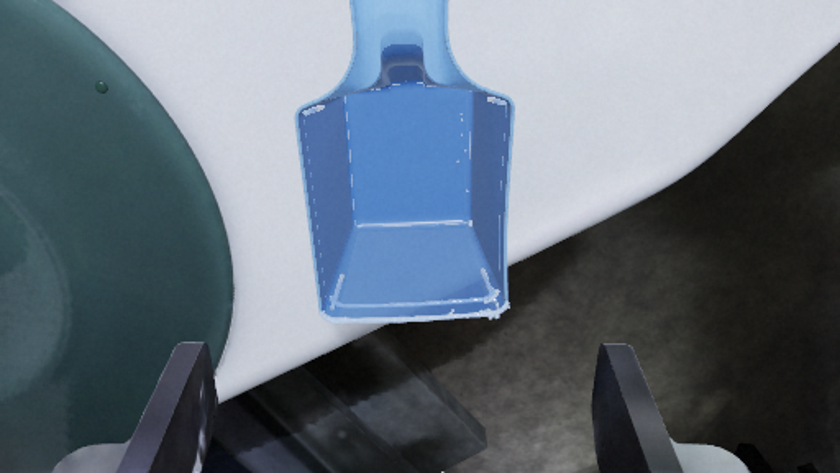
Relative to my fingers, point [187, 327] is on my left.
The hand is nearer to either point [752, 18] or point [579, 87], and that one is point [579, 87].
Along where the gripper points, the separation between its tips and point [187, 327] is 8.5 cm.
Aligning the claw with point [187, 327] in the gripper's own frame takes 8.9 cm left and 6.3 cm down.
